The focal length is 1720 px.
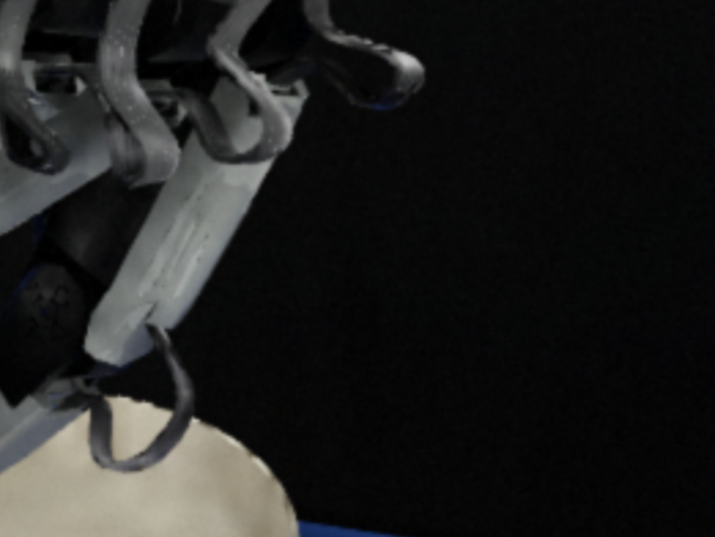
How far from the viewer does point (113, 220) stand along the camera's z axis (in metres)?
0.26

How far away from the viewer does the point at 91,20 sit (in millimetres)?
216

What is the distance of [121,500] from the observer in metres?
0.43

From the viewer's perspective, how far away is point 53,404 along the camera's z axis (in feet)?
0.91

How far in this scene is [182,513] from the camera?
414 mm

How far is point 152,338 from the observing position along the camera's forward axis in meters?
0.26

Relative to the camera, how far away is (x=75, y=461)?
1.440 ft

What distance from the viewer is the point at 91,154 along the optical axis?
0.24m
